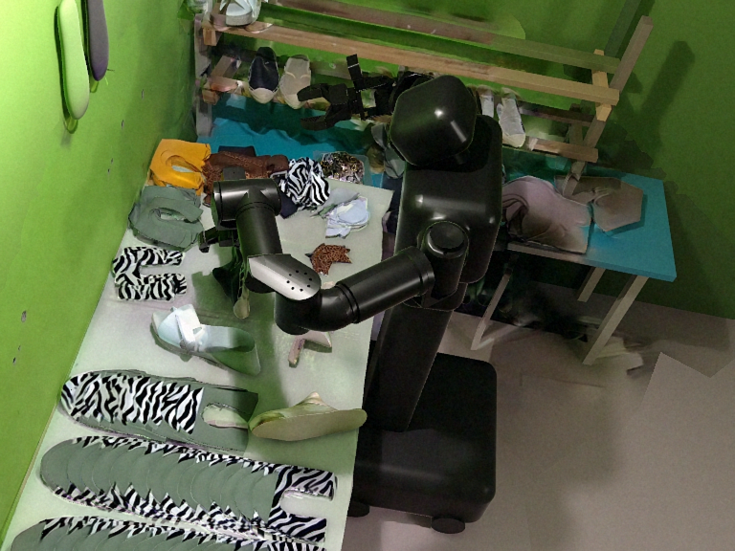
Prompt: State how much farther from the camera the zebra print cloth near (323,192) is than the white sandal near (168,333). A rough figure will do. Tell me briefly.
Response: by 0.4 metres

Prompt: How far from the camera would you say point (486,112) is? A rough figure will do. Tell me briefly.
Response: Somewhere near 2.3 metres.

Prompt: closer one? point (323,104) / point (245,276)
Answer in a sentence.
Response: I'd say point (245,276).

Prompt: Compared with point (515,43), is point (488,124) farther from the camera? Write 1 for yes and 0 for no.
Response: 0

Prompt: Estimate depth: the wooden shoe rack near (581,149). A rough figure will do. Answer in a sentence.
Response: That's 2.3 metres.

